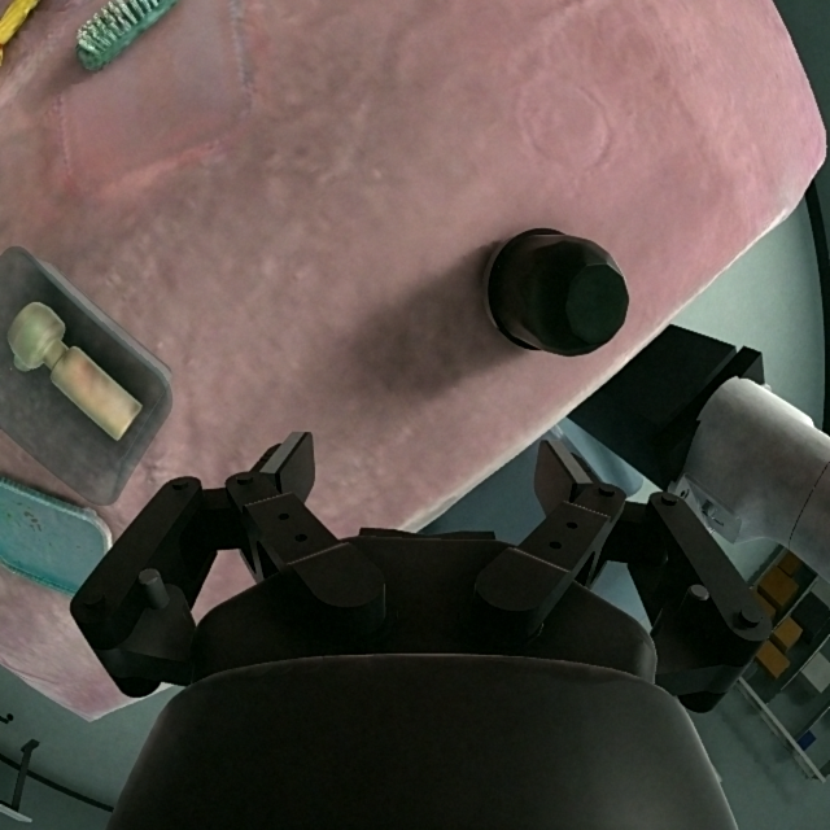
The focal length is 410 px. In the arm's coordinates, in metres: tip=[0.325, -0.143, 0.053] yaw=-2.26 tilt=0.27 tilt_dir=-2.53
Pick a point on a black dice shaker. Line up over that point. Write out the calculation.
Black dice shaker: pixel (568, 292)
Going straight down, the gripper lands at: (378, 367)
Error right in the image ~ 0.086 m
Error up in the image ~ 0.059 m
Image right, in the arm's axes = (cos(yaw), sin(yaw)) = (cos(-2.26), sin(-2.26)) = (-0.636, -0.772)
Image up, in the arm's axes = (-sin(yaw), cos(yaw)) = (0.772, -0.636)
Move = error right * image right + error up * image up = 0.086 * (-0.636, -0.772) + 0.059 * (0.772, -0.636) = (-0.009, -0.104) m
Target = tip + move = (0.325, -0.143) + (-0.009, -0.104) = (0.316, -0.247) m
Distance to move = sqrt((-0.009)**2 + (-0.104)**2) = 0.104 m
Lined up to begin with (within 0.02 m)? 0.104 >= 0.02, so no
